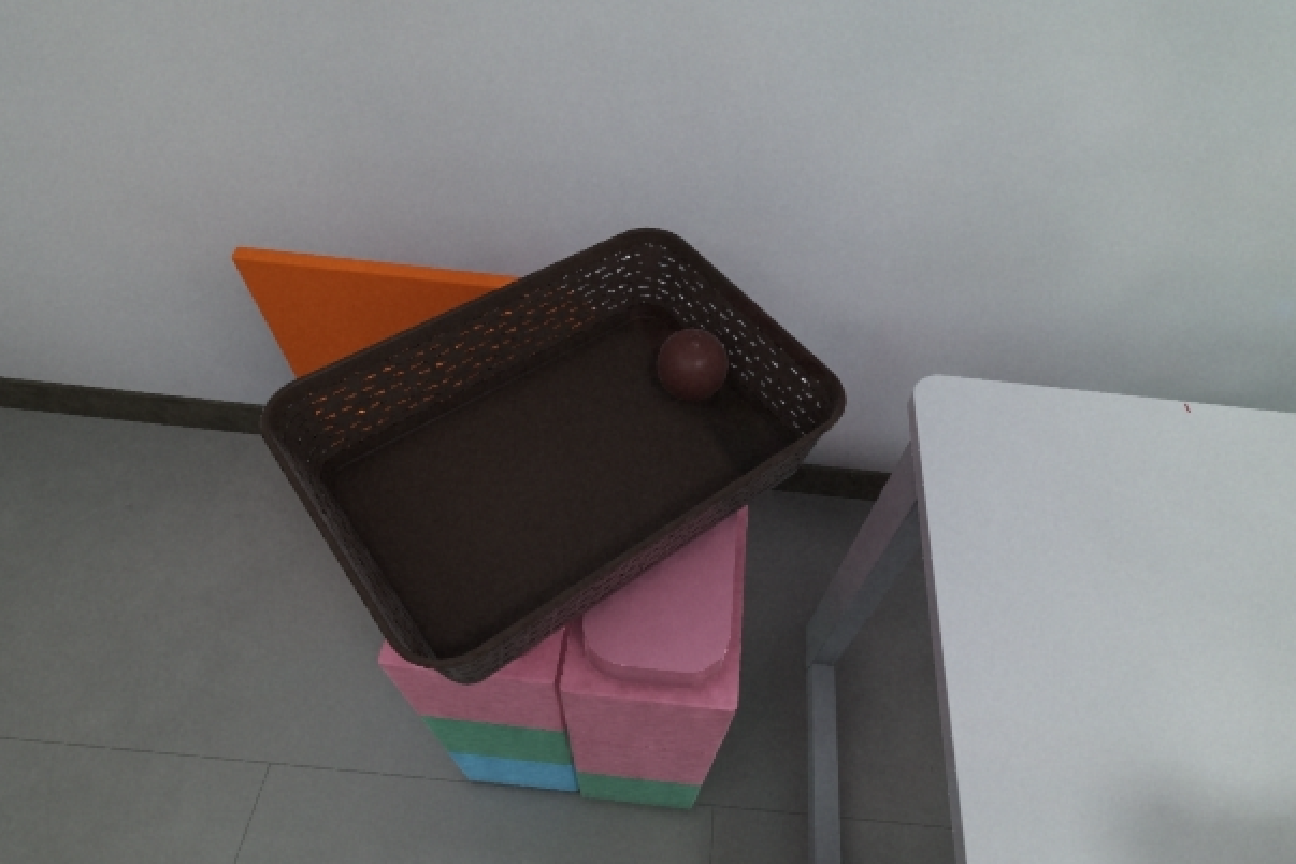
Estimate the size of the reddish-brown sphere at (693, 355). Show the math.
Real size ≈ 7.1 cm
Opposite edges: (693, 328), (693, 401)
Apparent size = 401 − 328 = 73 px
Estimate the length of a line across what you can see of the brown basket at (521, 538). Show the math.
Real size ≈ 44.0 cm
Opposite edges: (339, 562), (743, 293)
Apparent size = √((743 − 339)² + (562 − 293)²) = 485 px
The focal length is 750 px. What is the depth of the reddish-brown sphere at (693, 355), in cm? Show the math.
Distance from the camera = focal length × real size ÷ apparent size = 750 × 7.1 ÷ 73 = 72.9 cm
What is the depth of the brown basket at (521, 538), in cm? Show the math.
Distance from the camera = focal length × real size ÷ apparent size = 750 × 44.0 ÷ 485 = 68.0 cm
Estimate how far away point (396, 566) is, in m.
0.66
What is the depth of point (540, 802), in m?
1.04
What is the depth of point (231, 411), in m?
1.28
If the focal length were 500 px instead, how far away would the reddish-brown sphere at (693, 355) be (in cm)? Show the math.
Distance from the camera = focal length × real size ÷ apparent size = 500 × 7.1 ÷ 73 = 48.6 cm
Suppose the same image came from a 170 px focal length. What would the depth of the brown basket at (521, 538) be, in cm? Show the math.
Distance from the camera = focal length × real size ÷ apparent size = 170 × 44.0 ÷ 485 = 15.4 cm
